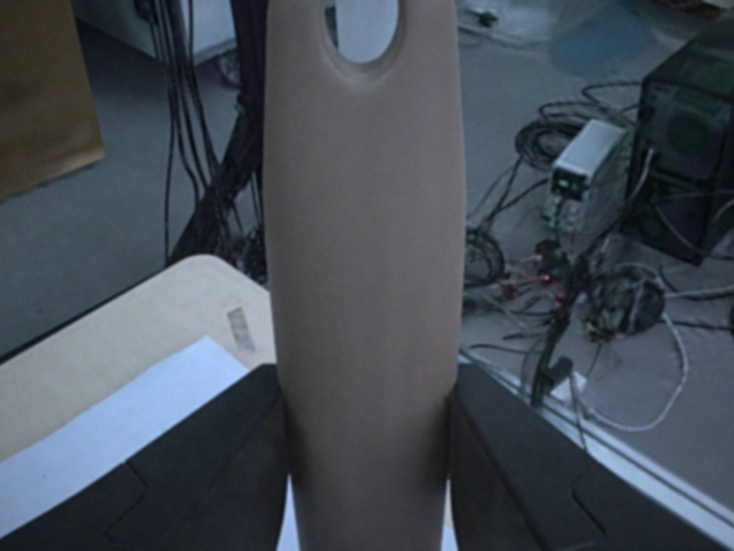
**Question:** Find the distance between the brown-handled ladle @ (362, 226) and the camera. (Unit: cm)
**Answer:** Looks like 9.6 centimeters.

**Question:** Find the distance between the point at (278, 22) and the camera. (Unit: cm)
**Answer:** Looks like 9.2 centimeters.

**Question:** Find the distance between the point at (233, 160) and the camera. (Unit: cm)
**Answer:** Looks like 150.0 centimeters.

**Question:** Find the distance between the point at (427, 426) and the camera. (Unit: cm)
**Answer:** Looks like 10.7 centimeters.

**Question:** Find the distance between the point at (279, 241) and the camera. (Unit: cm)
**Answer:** Looks like 9.9 centimeters.

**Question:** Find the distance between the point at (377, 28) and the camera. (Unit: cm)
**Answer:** Looks like 16.6 centimeters.

